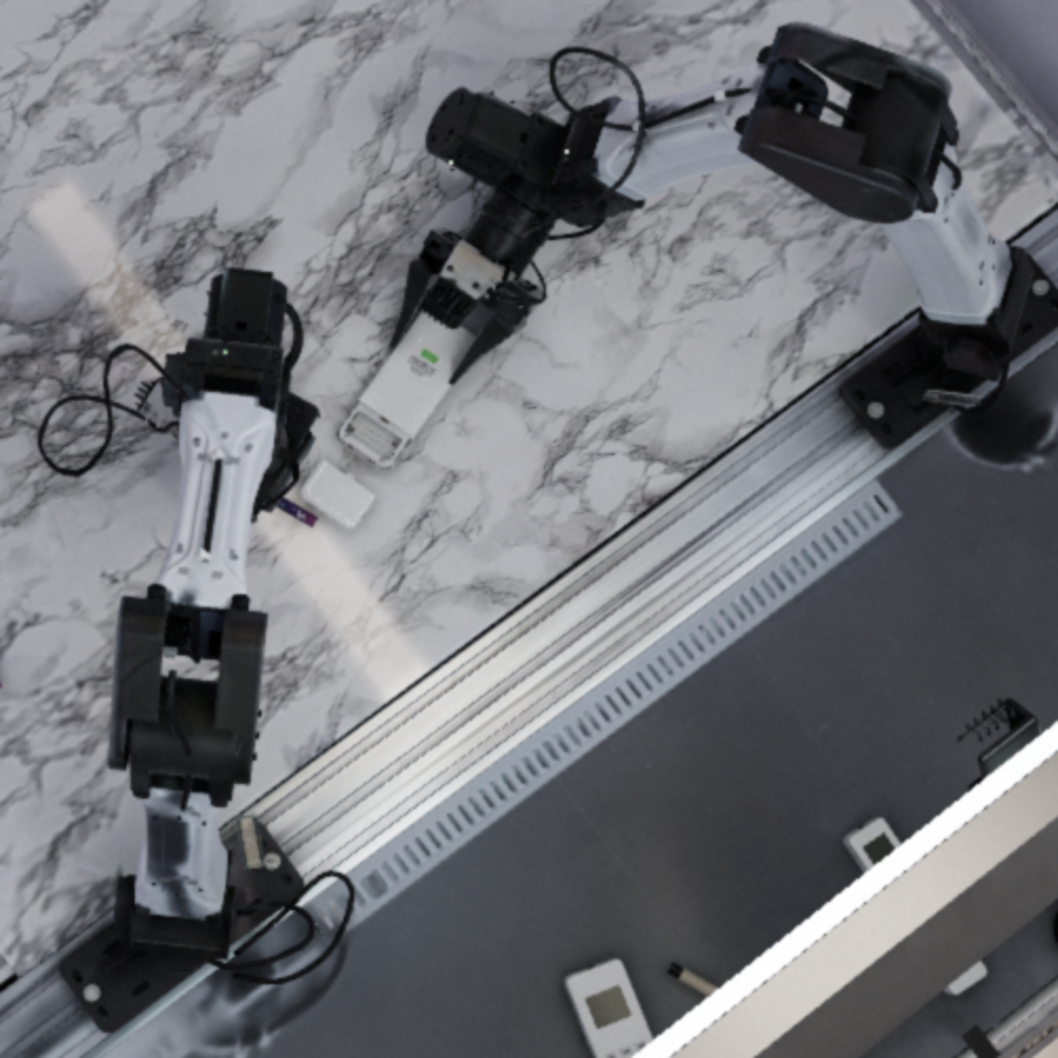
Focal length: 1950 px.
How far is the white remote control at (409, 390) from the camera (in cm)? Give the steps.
Real size ≈ 5.6 cm
Endpoints: (379, 369), (434, 408)
Apparent size = √((434 - 379)² + (408 - 369)²) = 67 px
Depth = focal length × real size / apparent size = 1950 × 5.6 / 67 = 163.0 cm
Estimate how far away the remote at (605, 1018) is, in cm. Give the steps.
Real size ≈ 5.0 cm
Endpoints: (581, 1028), (640, 1005)
Apparent size = √((640 - 581)² + (1028 - 1005)²) = 63 px
Depth = focal length × real size / apparent size = 1950 × 5.0 / 63 = 154.8 cm
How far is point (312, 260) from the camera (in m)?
1.652
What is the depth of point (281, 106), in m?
1.672
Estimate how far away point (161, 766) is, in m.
1.218
